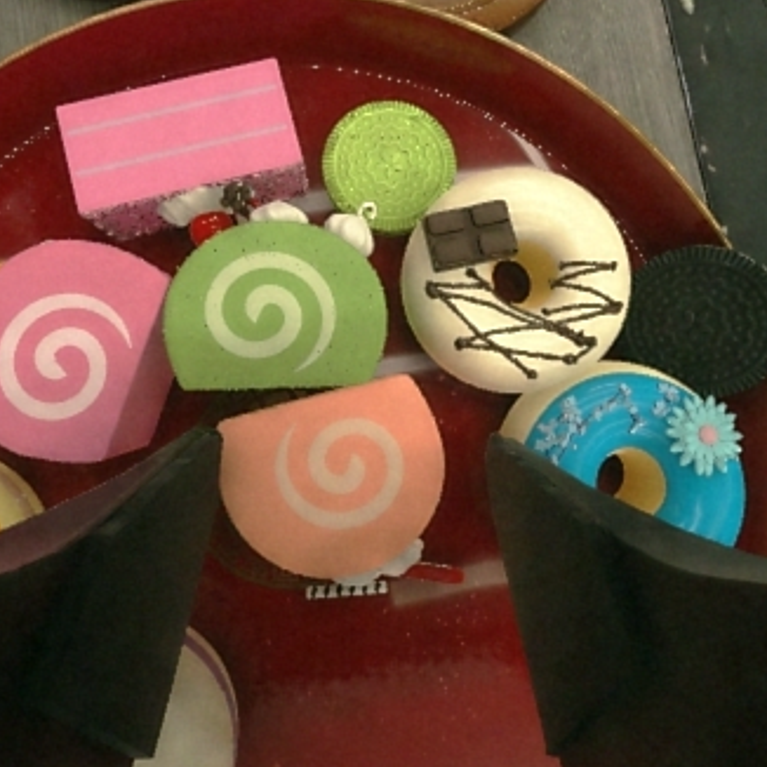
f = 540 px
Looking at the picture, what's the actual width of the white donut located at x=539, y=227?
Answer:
6.6 centimeters
